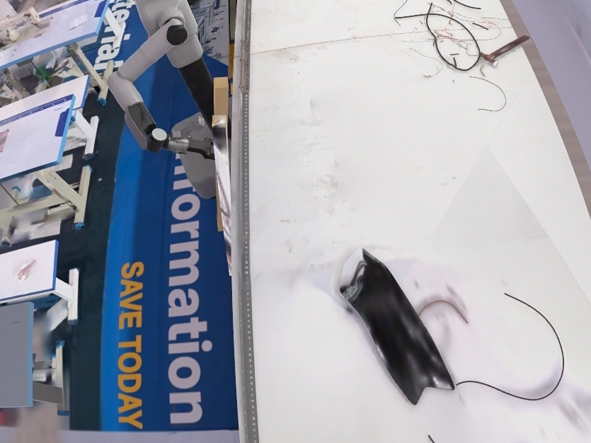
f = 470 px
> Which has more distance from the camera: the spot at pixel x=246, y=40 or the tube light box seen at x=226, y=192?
the spot at pixel x=246, y=40
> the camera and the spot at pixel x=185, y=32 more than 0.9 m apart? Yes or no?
yes
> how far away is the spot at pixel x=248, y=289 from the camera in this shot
~1.60 m
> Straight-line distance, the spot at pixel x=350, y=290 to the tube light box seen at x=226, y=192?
~0.58 m
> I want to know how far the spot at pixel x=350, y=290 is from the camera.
~1.50 m
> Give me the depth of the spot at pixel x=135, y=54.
~1.65 m
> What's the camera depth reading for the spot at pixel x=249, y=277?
~1.62 m
